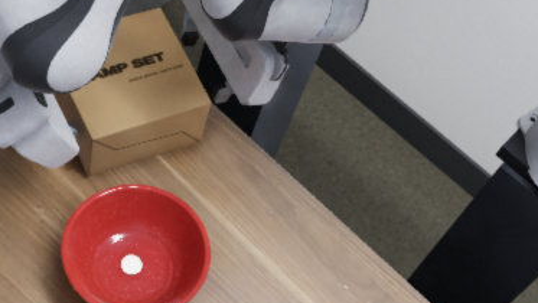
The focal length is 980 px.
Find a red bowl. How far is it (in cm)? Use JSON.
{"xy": [93, 241], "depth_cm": 111.7}
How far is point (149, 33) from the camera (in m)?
1.188
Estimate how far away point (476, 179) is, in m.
2.304
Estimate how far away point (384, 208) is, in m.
2.280
